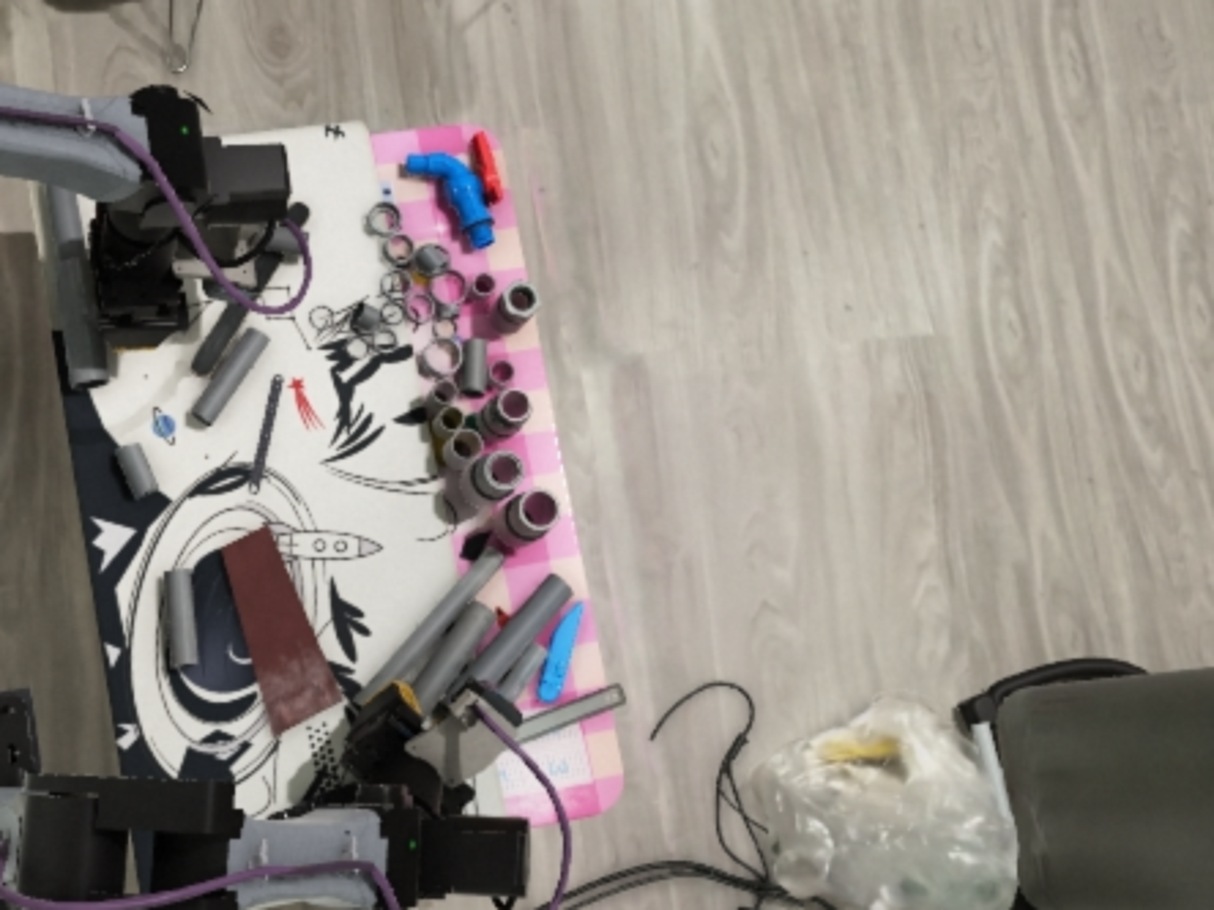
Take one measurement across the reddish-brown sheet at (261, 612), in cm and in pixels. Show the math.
Real size ≈ 15.6 cm
Edges: (232, 543), (308, 718)
Size in pixels = √((308 − 232)² + (718 − 543)²) = 191 px
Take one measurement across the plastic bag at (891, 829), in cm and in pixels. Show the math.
Real size ≈ 24.1 cm
Edges: (782, 886), (989, 779)
Size in pixels = √((989 − 782)² + (886 − 779)²) = 233 px
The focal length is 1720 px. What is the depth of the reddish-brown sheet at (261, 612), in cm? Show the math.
Distance from the camera = focal length × real size ÷ size in pixels = 1720 × 15.6 ÷ 191 = 140.5 cm
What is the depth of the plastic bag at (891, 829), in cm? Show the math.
Distance from the camera = focal length × real size ÷ size in pixels = 1720 × 24.1 ÷ 233 = 177.9 cm
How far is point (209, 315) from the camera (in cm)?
146.1
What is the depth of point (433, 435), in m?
1.473
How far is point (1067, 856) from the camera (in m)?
1.660
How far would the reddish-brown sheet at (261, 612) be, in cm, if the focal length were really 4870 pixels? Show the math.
Distance from the camera = focal length × real size ÷ size in pixels = 4870 × 15.6 ÷ 191 = 397.8 cm
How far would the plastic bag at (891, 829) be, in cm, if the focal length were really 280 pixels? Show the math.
Distance from the camera = focal length × real size ÷ size in pixels = 280 × 24.1 ÷ 233 = 29.0 cm
